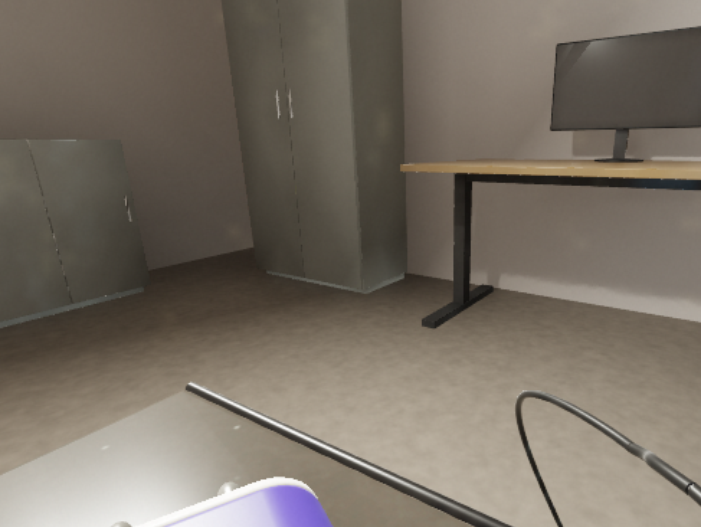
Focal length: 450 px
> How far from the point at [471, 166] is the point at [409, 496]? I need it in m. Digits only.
1.70
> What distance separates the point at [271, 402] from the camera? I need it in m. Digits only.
1.54
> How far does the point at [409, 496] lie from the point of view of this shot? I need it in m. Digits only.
0.11
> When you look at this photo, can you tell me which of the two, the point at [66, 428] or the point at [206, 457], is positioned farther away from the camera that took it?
point at [66, 428]
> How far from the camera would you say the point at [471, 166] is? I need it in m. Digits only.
1.69
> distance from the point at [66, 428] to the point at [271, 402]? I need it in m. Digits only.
0.59
